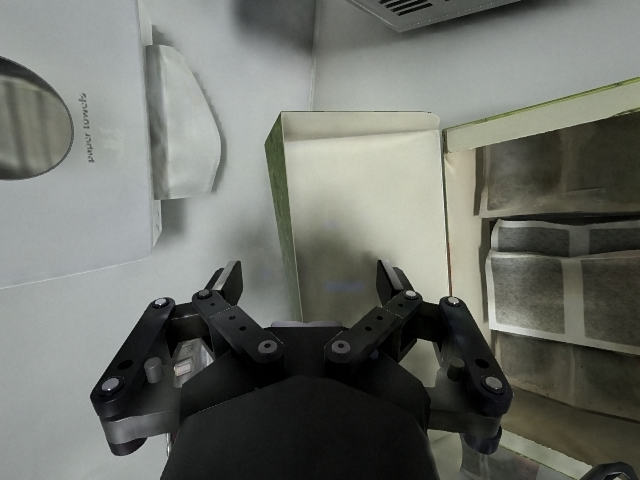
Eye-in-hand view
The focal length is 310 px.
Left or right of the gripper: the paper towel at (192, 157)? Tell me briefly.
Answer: The answer is left.
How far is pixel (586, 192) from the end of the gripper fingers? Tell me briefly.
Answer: 204 millimeters from the fingertips.
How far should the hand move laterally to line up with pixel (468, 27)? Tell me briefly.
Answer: Around 163 millimeters right.
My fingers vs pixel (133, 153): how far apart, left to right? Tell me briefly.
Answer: Estimate: 146 millimeters left.
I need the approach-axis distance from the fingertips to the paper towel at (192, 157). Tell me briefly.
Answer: 156 millimeters.
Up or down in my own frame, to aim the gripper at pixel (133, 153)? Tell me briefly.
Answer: Move up.
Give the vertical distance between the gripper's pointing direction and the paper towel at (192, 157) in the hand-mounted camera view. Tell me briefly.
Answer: I'd say 49 millimeters up.
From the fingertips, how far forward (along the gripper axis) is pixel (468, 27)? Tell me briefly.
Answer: 203 millimeters along the approach axis.
